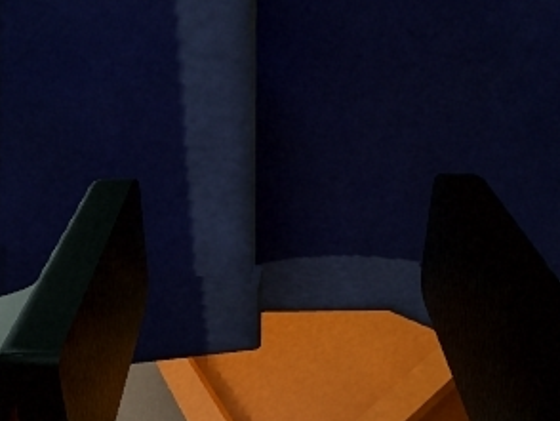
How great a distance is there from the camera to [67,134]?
0.411 ft

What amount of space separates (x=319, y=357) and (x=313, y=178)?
34.5 cm

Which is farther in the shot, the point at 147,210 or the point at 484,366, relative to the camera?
the point at 147,210

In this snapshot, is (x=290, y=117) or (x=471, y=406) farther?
(x=290, y=117)

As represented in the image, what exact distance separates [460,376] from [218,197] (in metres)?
0.072

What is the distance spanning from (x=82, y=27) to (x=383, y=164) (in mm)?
105

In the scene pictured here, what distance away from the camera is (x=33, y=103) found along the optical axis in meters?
0.121

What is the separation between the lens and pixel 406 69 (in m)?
0.170

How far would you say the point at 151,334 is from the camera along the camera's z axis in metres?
0.156

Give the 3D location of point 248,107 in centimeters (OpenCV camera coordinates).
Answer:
(-0.7, -2.2, 12.5)

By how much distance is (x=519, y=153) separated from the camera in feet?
0.616

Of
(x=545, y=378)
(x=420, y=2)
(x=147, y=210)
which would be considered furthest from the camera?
(x=420, y=2)

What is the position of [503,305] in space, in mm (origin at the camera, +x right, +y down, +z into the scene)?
(23, 10, 63)

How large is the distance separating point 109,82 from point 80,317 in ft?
0.239

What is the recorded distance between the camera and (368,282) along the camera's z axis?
21.7cm

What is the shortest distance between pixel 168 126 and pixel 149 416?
1.566ft

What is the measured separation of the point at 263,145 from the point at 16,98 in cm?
8.0

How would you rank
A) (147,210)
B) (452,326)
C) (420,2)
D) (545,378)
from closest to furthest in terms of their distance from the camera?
(545,378) < (452,326) < (147,210) < (420,2)

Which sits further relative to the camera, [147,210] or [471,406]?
[147,210]

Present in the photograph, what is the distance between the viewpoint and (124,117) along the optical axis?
12.4 centimetres

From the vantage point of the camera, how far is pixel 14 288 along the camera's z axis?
0.476 ft

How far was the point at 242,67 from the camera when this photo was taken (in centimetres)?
12.1

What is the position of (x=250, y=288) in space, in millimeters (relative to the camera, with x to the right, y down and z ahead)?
(-7, 19, 148)
